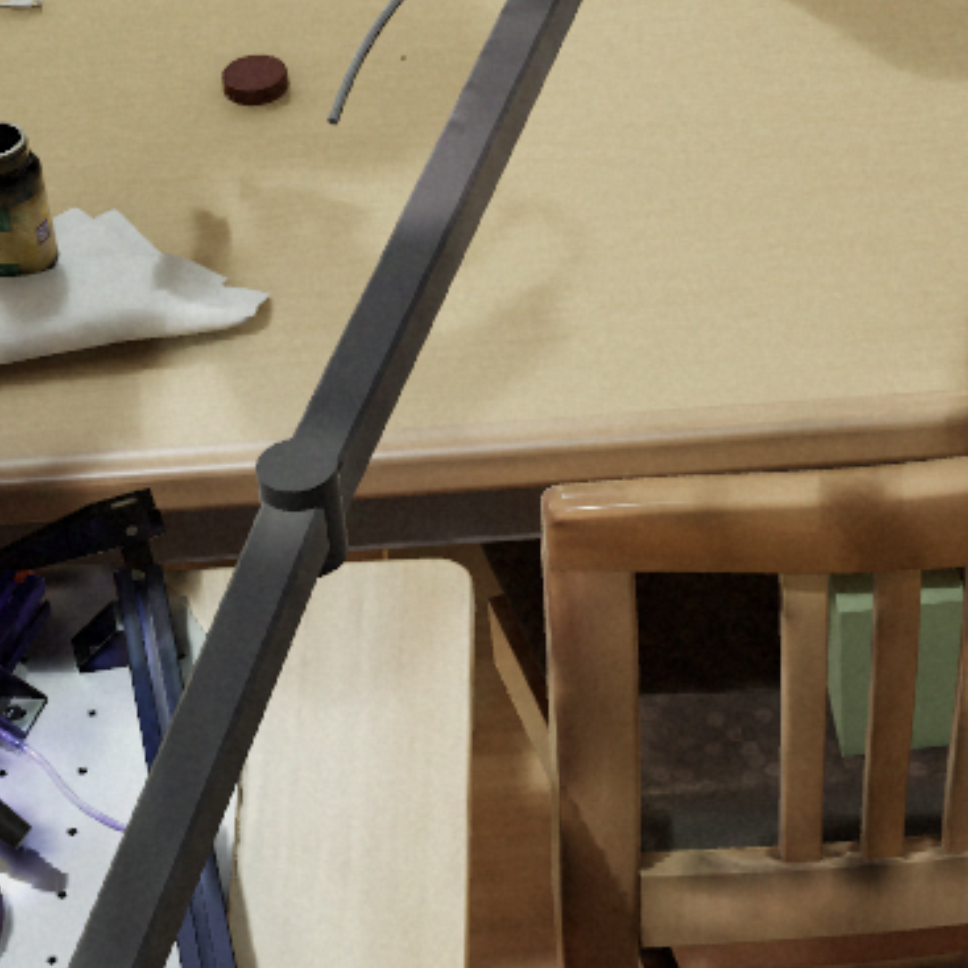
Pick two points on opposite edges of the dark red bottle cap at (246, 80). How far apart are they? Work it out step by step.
Physical size ≈ 4.2 cm
Endpoints: (221, 80), (289, 80)
Size in pixels = 289 - 221 = 68 px
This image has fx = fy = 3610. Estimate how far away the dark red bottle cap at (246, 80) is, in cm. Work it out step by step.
Distance = focal length * physical size / size in pixels = 3610 * 4.2 / 68 = 223.0 cm
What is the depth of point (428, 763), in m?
1.763
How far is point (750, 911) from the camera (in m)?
2.001
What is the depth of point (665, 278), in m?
2.049
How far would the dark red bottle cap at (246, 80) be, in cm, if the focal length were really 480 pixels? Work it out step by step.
Distance = focal length * physical size / size in pixels = 480 * 4.2 / 68 = 29.6 cm
